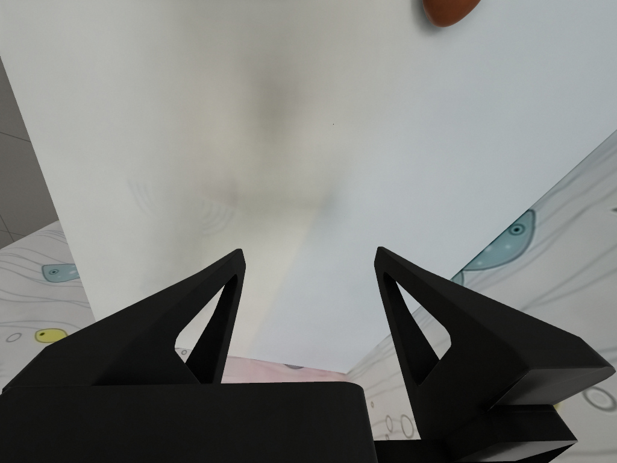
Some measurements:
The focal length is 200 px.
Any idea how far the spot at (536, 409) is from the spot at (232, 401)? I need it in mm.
74 millimetres.
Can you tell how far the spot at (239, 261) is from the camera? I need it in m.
0.110 metres.
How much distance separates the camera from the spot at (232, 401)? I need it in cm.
3.6 centimetres.
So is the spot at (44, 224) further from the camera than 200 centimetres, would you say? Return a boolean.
False
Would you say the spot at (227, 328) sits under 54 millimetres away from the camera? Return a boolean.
False
